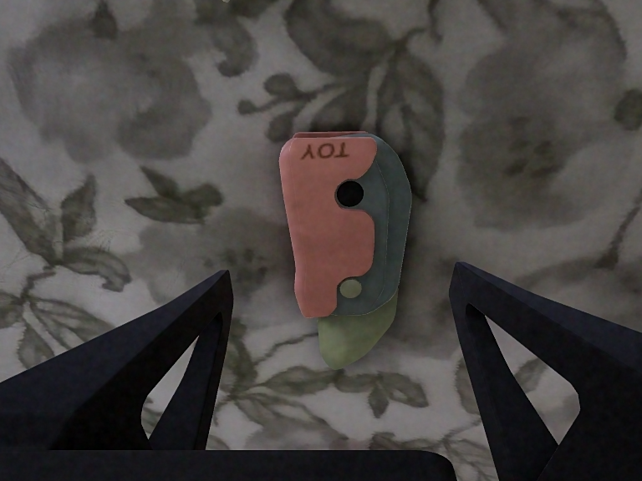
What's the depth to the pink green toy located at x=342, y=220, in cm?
13.3

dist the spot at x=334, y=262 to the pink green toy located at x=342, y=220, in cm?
1.7

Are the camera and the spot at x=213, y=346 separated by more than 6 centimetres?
yes

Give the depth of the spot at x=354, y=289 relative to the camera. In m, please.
0.146

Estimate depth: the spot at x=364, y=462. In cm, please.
4.6

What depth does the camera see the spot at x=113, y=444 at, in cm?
6.0

